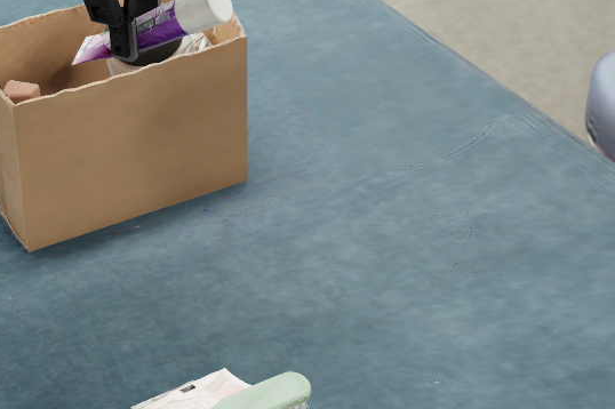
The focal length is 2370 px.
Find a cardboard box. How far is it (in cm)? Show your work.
Location: (94, 146)
Edge pixels: (78, 5), (146, 213)
Span in pixels = sqrt((146 - 78)^2 + (213 - 5)^2) = 219 px
Real span ≈ 20.1 cm
Distance from the camera = focal length * real span / span in pixels = 2370 * 20.1 / 219 = 217.5 cm
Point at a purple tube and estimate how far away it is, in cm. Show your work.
Location: (156, 23)
Edge pixels: (151, 10), (164, 44)
Span in pixels = sqrt((164 - 151)^2 + (44 - 10)^2) = 36 px
Real span ≈ 2.9 cm
Distance from the camera = focal length * real span / span in pixels = 2370 * 2.9 / 36 = 190.9 cm
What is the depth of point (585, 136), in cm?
361.0
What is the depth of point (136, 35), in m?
1.917
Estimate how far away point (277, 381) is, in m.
1.808
